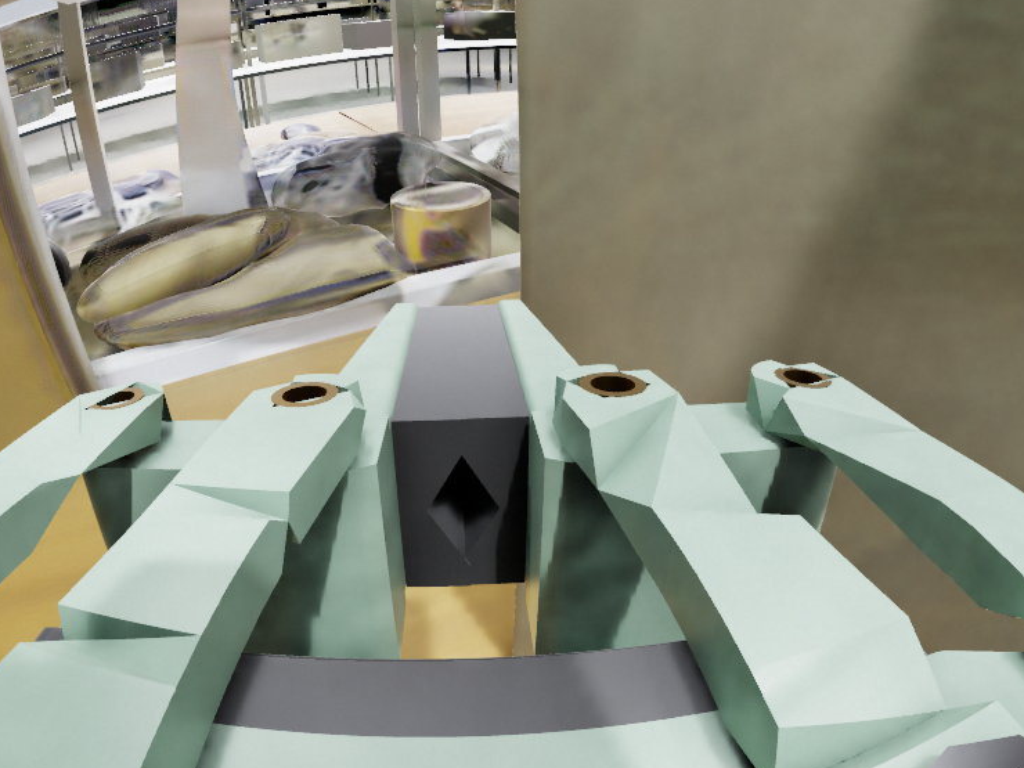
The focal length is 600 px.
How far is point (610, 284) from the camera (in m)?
0.114
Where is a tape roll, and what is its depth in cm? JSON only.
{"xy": [460, 212], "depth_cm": 45.3}
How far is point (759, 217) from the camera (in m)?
0.093
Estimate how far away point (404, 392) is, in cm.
6.7
